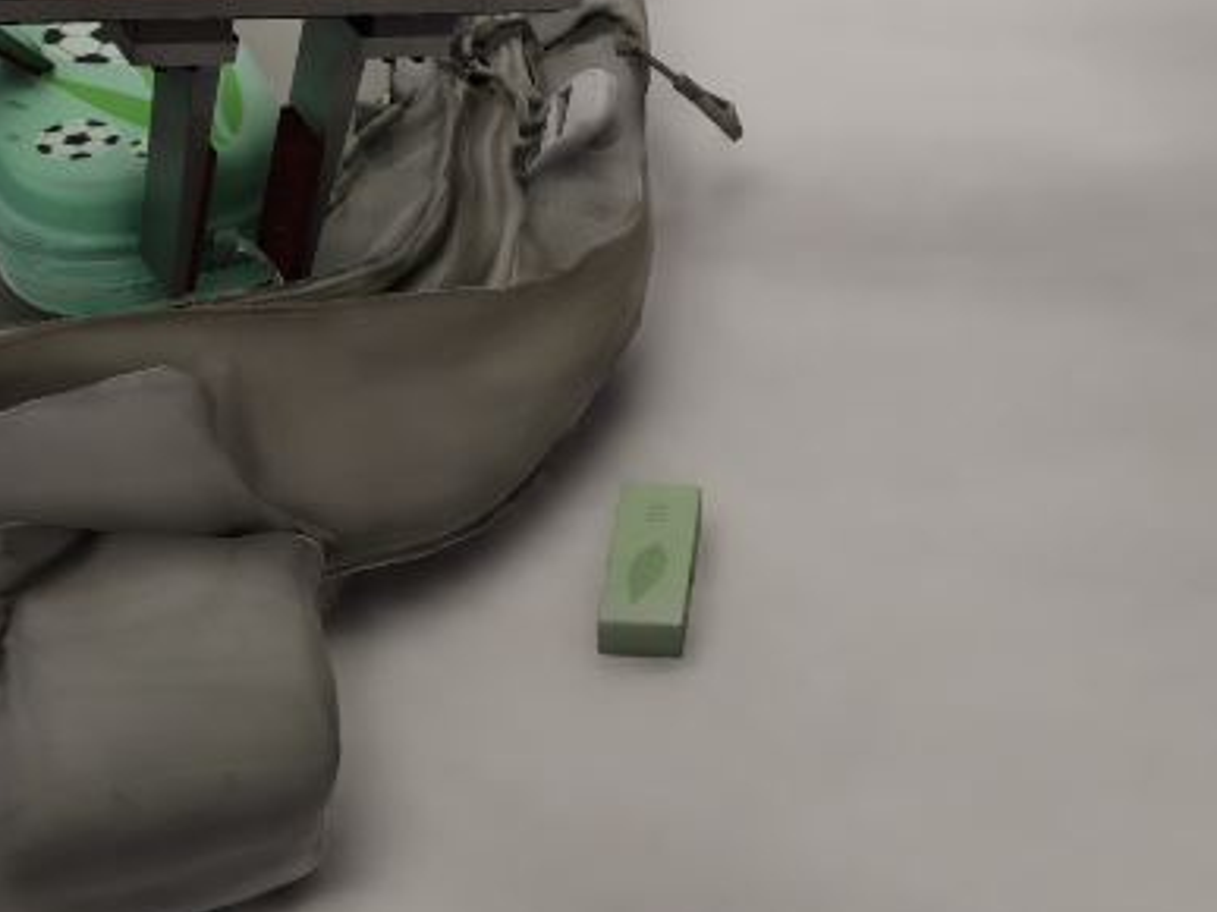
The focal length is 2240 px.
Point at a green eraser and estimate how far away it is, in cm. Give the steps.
Position in the image: (649, 533)
Endpoints: (607, 564), (694, 576)
Apparent size = √((694 - 607)² + (576 - 564)²) = 88 px
True size ≈ 2.2 cm
Depth = focal length × true size / apparent size = 2240 × 2.2 / 88 = 56.0 cm
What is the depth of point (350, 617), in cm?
54.5
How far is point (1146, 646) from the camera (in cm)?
54.5
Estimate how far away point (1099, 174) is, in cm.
74.0
